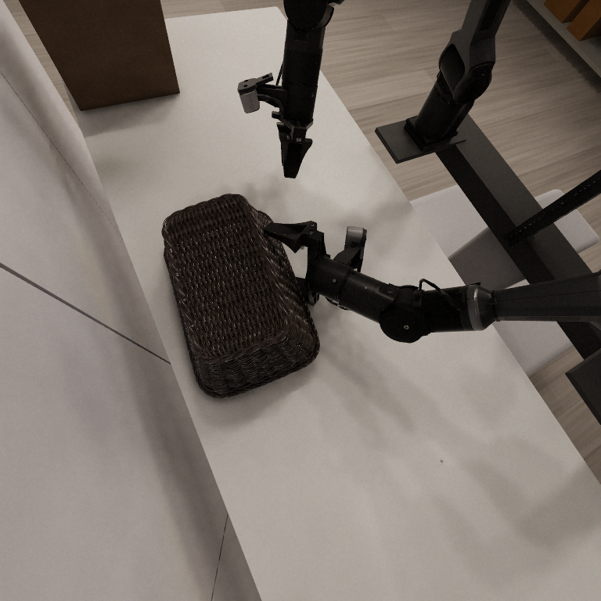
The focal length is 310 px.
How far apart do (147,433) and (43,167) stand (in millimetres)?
458

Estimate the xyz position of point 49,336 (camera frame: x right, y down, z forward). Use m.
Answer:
(-0.250, 0.036, 0.307)

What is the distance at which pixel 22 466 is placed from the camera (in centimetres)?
20.6

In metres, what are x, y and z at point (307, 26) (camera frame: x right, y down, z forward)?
(0.009, -0.369, 0.414)

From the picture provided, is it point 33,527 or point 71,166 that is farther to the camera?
point 71,166

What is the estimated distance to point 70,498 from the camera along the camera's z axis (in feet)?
0.783

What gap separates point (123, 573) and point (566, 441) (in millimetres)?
684

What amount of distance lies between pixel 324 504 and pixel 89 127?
797 mm

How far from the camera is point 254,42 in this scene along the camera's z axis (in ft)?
2.499

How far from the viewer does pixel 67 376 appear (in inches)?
12.16

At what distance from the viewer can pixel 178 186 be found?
59.1 centimetres

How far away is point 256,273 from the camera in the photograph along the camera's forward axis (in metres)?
0.414

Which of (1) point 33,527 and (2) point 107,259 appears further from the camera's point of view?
(2) point 107,259

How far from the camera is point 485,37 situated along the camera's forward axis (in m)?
0.491

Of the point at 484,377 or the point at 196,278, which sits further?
the point at 484,377

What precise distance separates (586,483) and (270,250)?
663 millimetres

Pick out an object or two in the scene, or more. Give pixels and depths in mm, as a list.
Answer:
- dark brown woven basket (239,357): 393 mm

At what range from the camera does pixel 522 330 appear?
1.102 metres
